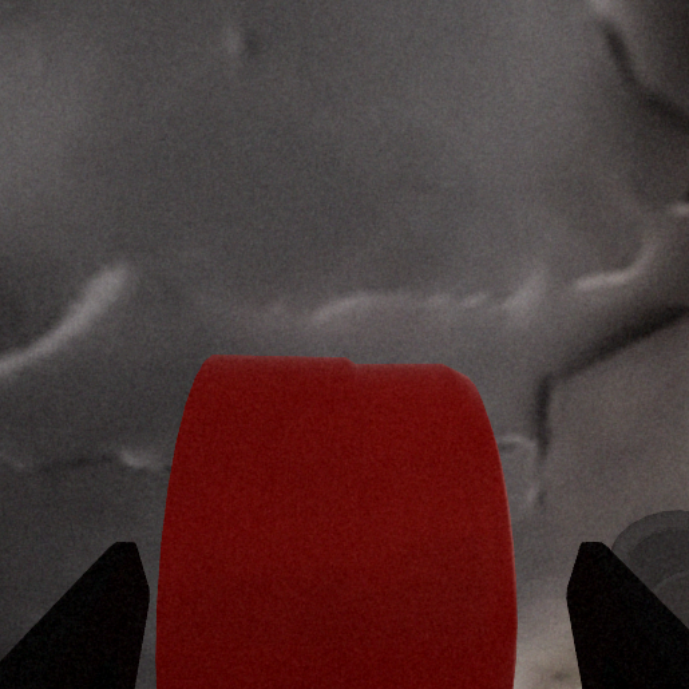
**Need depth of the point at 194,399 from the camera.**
about 83 millimeters

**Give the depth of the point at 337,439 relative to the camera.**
about 78 millimeters

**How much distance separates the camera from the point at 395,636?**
about 71 millimeters

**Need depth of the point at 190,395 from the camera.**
about 84 millimeters

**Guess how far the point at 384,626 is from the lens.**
about 71 millimeters

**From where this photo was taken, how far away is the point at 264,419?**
about 80 millimeters

